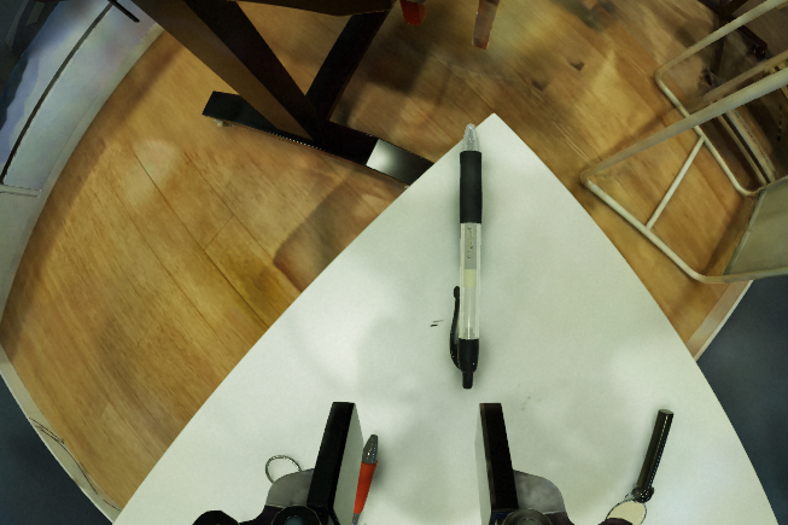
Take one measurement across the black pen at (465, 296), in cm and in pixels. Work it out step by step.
Actual size ~ 14.4 cm
Opposite edges: (464, 391), (468, 124)
Size in pixels = sqrt((468 - 464)**2 + (391 - 124)**2) = 267 px
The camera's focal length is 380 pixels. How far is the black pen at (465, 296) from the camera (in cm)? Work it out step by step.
Distance = focal length * actual size / size in pixels = 380 * 14.4 / 267 = 20.5 cm
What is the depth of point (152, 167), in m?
0.892
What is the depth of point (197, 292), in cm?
92.5
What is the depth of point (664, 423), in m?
0.204
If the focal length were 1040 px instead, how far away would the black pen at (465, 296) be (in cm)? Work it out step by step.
Distance = focal length * actual size / size in pixels = 1040 * 14.4 / 267 = 56.1 cm
